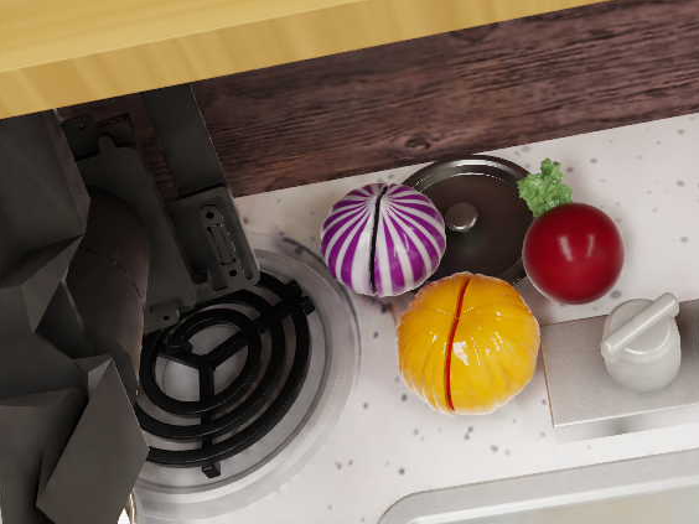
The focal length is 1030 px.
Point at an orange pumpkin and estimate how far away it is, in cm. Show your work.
Pixel: (483, 357)
Endpoints: (396, 343), (540, 343)
Apparent span = 540 − 396 = 144 px
Real span ≈ 6.2 cm
Distance = focal length × real span ÷ apparent span = 1030 × 6.2 ÷ 144 = 44.3 cm
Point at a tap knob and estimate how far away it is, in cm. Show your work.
Pixel: (643, 343)
Endpoints: (638, 298), (641, 391)
Apparent span = √((641 − 638)² + (391 − 298)²) = 93 px
Real span ≈ 3.9 cm
Distance = focal length × real span ÷ apparent span = 1030 × 3.9 ÷ 93 = 43.2 cm
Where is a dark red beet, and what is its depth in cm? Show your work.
Pixel: (585, 245)
Endpoints: (525, 271), (596, 207)
Apparent span = √((596 − 525)² + (271 − 207)²) = 96 px
Real span ≈ 4.4 cm
Distance = focal length × real span ÷ apparent span = 1030 × 4.4 ÷ 96 = 47.2 cm
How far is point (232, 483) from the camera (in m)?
0.45
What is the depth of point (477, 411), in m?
0.44
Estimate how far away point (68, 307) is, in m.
0.32
